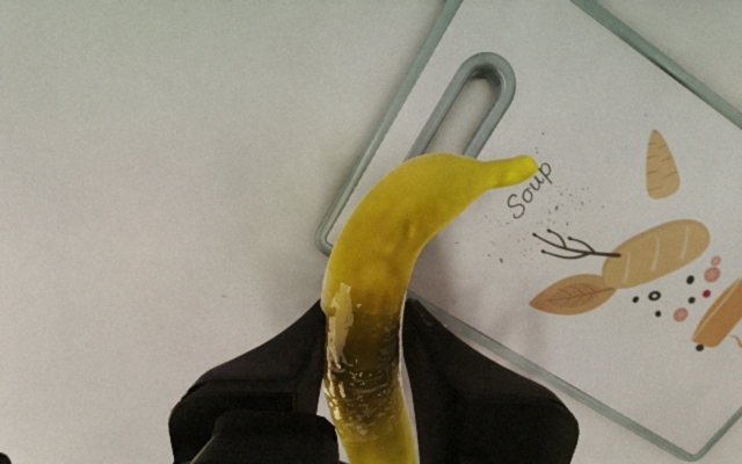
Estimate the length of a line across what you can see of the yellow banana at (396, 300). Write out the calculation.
Physical size ≈ 12.4 cm
Edge pixels: (339, 440), (458, 154)
Size in pixels = sqrt((458 - 339)^2 + (440 - 154)^2) = 310 px
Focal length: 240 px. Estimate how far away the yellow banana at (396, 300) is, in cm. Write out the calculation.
Depth = focal length * physical size / size in pixels = 240 * 12.4 / 310 = 9.6 cm
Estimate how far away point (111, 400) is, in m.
0.20
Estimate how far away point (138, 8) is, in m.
0.16
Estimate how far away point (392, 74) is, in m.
0.17
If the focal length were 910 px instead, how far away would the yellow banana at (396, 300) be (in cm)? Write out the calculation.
Depth = focal length * physical size / size in pixels = 910 * 12.4 / 310 = 36.4 cm
